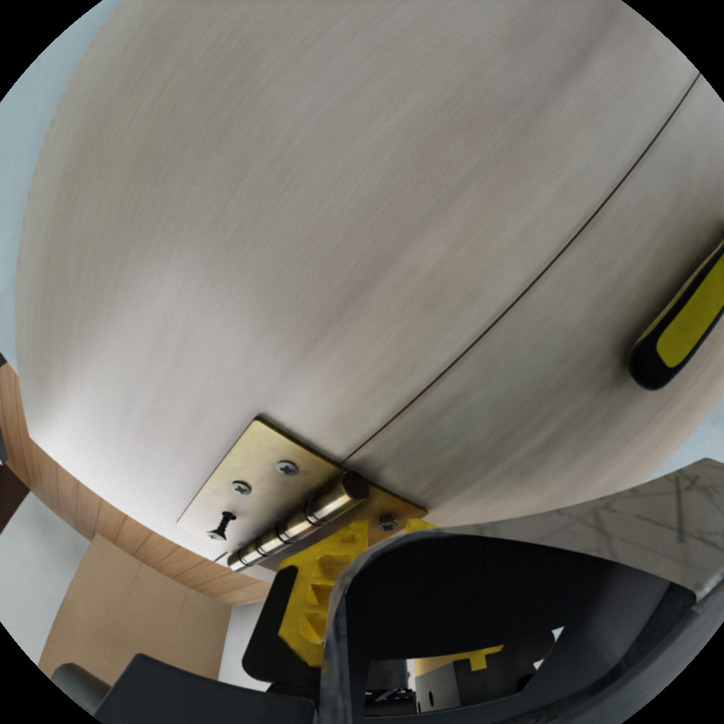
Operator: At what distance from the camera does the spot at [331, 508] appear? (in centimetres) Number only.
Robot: 9.2
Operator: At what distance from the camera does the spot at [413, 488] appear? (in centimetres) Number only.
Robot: 10.4
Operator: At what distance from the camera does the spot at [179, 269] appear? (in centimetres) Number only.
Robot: 6.7
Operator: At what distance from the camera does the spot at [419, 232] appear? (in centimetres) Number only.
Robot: 6.4
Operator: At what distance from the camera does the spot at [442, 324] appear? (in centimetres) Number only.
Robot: 7.4
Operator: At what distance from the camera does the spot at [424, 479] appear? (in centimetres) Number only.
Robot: 10.2
